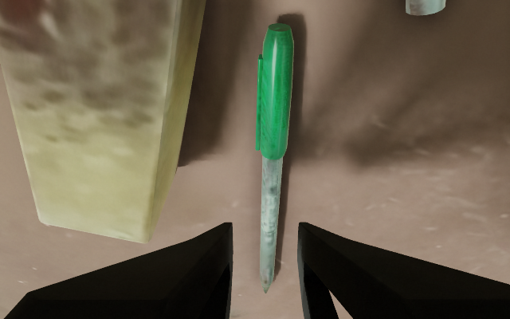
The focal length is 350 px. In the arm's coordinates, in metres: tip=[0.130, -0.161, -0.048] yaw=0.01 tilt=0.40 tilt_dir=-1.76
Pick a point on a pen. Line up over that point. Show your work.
Pen: pixel (269, 175)
Going straight down, the gripper lands at: (269, 189)
Offset right in the picture ≈ 0.000 m
Offset up in the picture ≈ 0.007 m
Picture right, in the arm's axes = (cos(yaw), sin(yaw)) = (cos(0.01), sin(0.01)) = (1.000, 0.010)
Picture up, in the arm's axes = (-sin(yaw), cos(yaw)) = (-0.010, 1.000)
Move = offset right × picture right + offset up × picture up = 0.000 × (1.000, 0.010) + 0.007 × (-0.010, 1.000) = (0.000, 0.007) m
Goal = tip + move = (0.130, -0.161) + (0.000, 0.007) = (0.130, -0.154) m
Distance to move = √(0.000² + 0.007²) = 0.007 m
Lined up before the move (within 0.02 m)? 0.007 < 0.02, so yes
